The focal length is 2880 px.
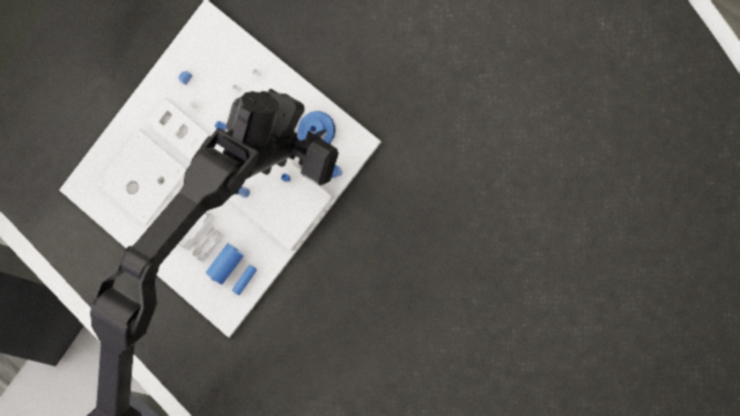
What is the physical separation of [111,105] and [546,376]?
0.847 metres

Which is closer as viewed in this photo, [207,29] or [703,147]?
[703,147]

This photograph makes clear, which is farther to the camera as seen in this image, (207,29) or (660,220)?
(207,29)

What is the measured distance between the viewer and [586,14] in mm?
4343

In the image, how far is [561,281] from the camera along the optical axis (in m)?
4.291

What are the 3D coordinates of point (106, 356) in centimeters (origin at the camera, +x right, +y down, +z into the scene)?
(-38.7, 21.8, 423.7)

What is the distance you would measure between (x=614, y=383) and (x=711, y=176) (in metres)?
0.336

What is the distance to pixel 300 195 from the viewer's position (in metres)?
4.431

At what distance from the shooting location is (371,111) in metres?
4.436

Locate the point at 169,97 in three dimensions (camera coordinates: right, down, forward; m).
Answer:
(-0.316, -0.174, 4.546)

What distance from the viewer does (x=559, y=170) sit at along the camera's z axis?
4320mm

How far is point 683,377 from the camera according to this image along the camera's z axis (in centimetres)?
420.9

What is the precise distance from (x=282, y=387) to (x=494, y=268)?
37.8cm

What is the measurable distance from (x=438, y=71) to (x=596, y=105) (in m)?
0.257

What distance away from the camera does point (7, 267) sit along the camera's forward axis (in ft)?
15.824

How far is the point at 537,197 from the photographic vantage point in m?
4.325
